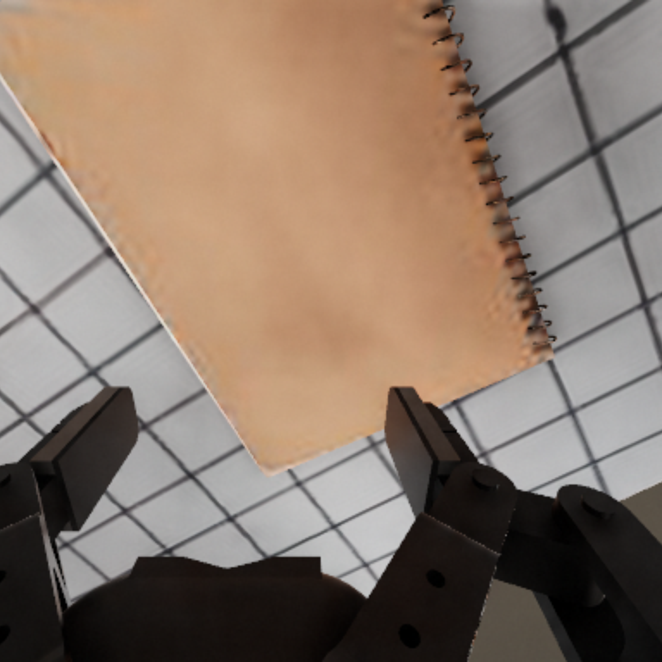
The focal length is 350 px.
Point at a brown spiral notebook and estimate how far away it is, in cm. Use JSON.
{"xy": [326, 252], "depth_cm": 14.3}
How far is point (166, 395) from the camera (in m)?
0.18
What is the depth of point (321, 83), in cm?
12.3
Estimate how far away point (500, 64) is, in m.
0.13
